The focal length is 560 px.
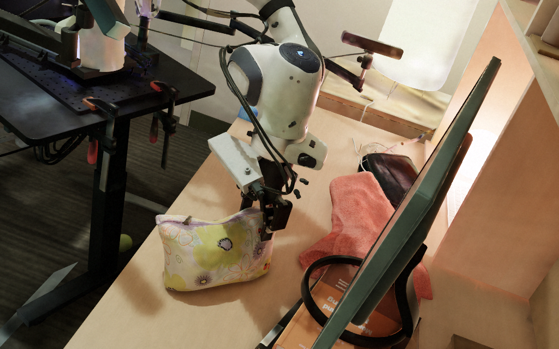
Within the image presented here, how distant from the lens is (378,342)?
894 millimetres

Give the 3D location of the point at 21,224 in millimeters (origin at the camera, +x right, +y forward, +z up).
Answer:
(-951, 2042, -184)

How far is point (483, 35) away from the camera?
151.3 cm

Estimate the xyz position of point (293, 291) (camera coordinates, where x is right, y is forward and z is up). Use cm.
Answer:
(2.7, 105.2, -22.2)

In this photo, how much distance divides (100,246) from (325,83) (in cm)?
97.3

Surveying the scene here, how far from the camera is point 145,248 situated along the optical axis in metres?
1.04

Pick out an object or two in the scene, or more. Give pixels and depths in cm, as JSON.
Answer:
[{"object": "computer monitor", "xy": [402, 239], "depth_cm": 56.4}, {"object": "floral pouch", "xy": [221, 241], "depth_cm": 95.7}]

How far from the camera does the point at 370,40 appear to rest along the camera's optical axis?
4.898 ft

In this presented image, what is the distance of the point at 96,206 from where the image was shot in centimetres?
165.2

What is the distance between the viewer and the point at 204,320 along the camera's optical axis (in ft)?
3.08

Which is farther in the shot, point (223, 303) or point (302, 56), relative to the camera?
point (223, 303)

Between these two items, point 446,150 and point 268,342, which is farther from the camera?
point 268,342

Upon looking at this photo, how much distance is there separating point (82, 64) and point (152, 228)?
0.93 metres

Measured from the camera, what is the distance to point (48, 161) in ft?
4.77

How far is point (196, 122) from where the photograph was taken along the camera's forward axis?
9.511ft

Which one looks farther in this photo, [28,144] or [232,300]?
[28,144]

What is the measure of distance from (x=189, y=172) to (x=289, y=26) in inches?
66.23

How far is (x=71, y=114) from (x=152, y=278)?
0.55 metres
